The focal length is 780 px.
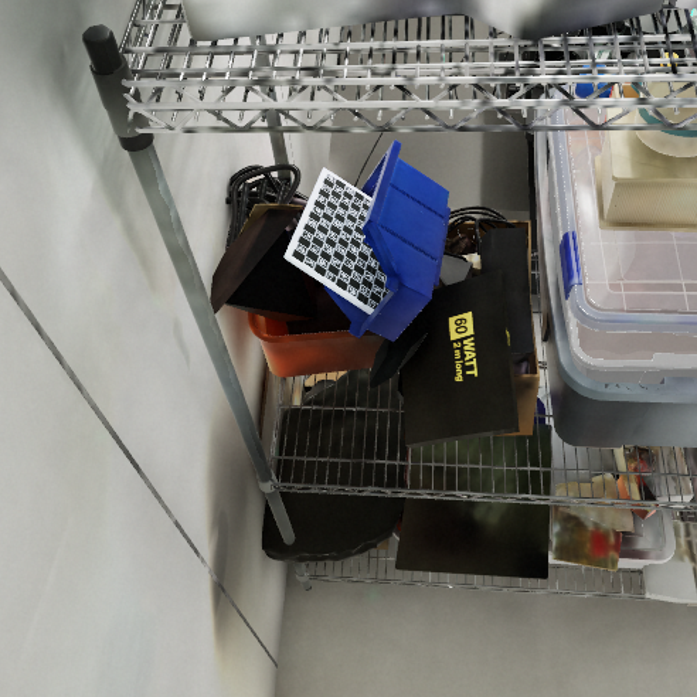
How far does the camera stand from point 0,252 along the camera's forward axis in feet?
1.970

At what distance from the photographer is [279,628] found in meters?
1.869

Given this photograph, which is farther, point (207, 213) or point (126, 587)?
point (207, 213)

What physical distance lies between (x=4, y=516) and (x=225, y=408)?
710mm

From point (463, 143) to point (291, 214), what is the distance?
5.503ft

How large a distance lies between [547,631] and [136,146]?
5.134 feet

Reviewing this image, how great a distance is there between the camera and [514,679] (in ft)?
5.880

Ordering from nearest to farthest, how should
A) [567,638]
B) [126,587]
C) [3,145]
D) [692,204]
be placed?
[3,145], [126,587], [692,204], [567,638]

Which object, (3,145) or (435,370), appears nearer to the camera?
(3,145)

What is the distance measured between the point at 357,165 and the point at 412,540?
1530 mm

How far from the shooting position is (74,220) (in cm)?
72.9

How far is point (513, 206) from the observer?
257.5 cm

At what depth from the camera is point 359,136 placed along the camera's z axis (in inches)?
110.62

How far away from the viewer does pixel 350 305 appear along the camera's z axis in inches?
44.98

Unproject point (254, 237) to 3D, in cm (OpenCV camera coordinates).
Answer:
(-14.5, -17.2, 120.6)

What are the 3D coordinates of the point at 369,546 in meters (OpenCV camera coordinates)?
(0.044, 0.420, 1.664)

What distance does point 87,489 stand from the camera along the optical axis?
0.764m
